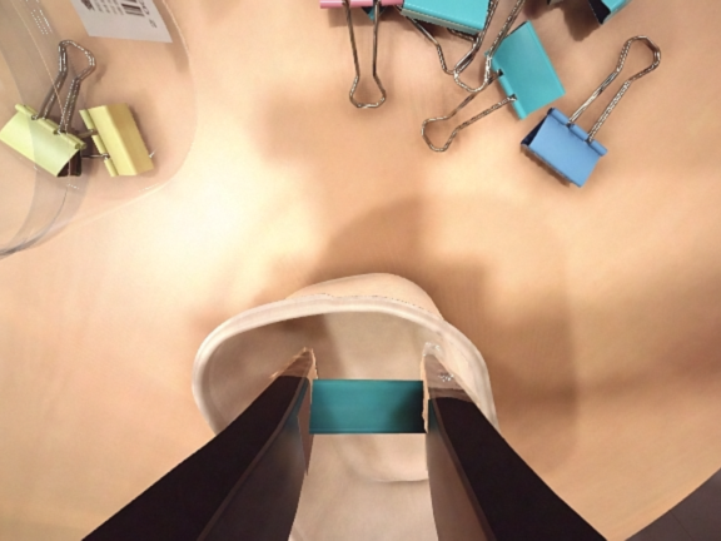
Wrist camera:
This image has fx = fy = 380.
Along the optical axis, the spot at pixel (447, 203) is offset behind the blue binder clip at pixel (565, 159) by 25 millimetres.
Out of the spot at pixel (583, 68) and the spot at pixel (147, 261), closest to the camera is the spot at pixel (583, 68).
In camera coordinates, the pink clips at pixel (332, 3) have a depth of 116 millimetres.
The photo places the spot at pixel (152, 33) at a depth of 125 millimetres.
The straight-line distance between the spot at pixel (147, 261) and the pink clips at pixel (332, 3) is 144 millimetres.
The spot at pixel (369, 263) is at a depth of 176 millimetres.
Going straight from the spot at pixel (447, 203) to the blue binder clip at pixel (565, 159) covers 46 millimetres.
